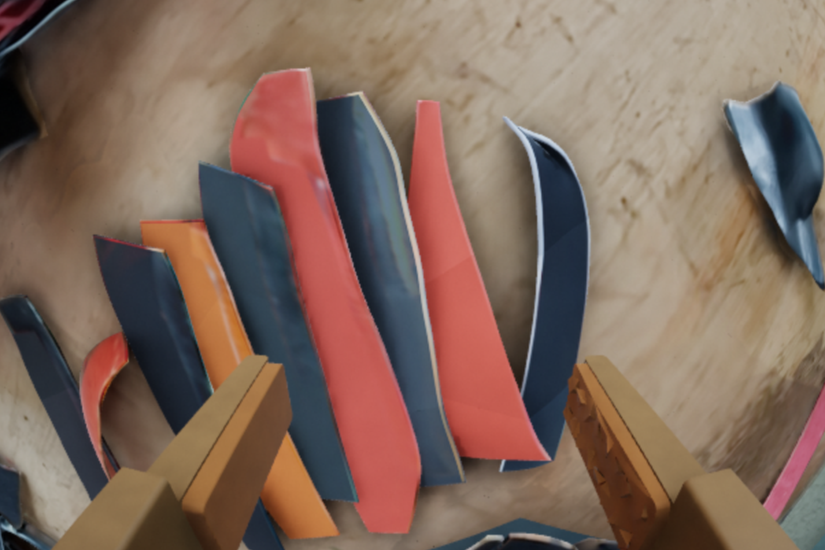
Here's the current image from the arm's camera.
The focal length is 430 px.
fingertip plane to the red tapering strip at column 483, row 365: 66 mm
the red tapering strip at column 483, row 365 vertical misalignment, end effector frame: down 33 mm
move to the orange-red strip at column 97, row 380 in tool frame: left 126 mm, down 37 mm and forward 45 mm
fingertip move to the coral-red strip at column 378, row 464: left 19 mm, down 81 mm and forward 66 mm
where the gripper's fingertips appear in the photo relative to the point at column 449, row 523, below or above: above
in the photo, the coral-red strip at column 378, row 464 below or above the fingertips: below
